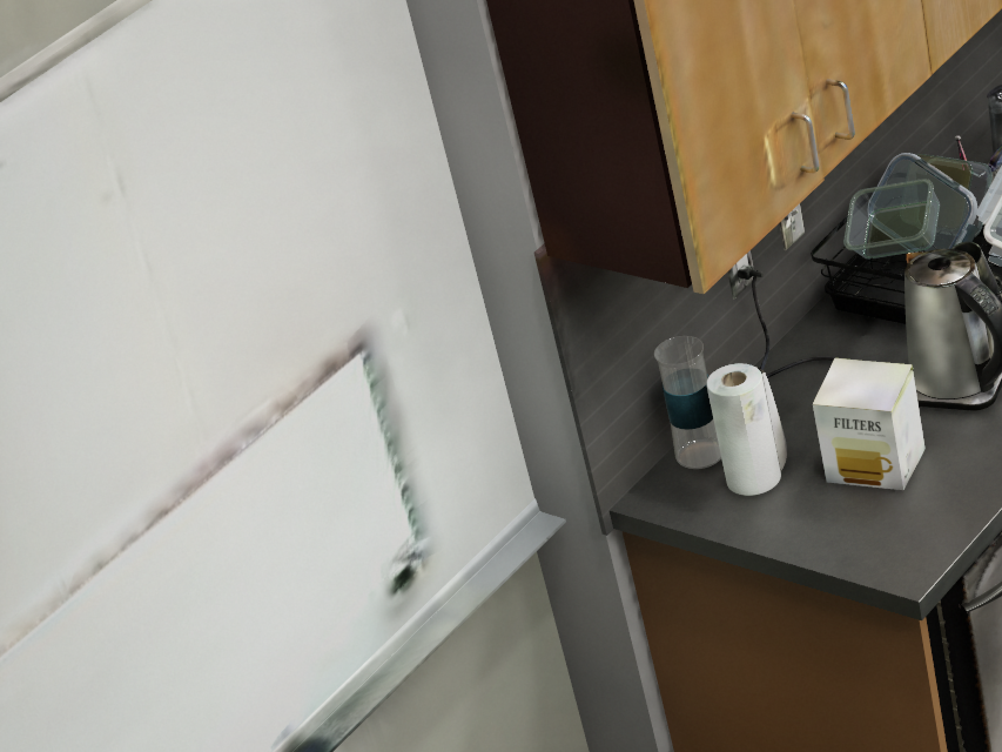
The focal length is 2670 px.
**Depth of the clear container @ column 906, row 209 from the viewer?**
Approx. 4.83 m.

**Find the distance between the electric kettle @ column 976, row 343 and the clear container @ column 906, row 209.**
Approx. 0.46 m.

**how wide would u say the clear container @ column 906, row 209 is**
Approx. 0.17 m.

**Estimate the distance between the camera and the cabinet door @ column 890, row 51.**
Approx. 4.31 m.

